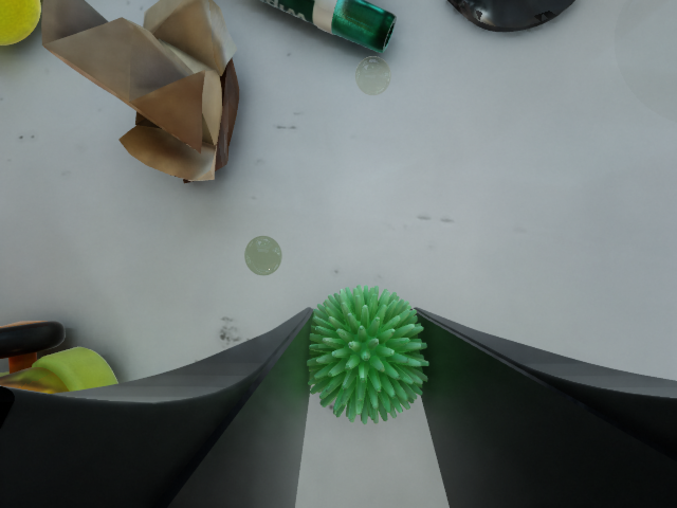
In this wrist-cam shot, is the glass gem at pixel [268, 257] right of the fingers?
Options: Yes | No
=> No
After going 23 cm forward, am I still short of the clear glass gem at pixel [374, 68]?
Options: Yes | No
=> No
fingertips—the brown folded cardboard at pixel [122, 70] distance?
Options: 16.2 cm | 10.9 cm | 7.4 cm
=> 10.9 cm
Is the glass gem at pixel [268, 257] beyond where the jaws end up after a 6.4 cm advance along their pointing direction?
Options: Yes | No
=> No
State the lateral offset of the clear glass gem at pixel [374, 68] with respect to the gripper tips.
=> 1.1 cm right
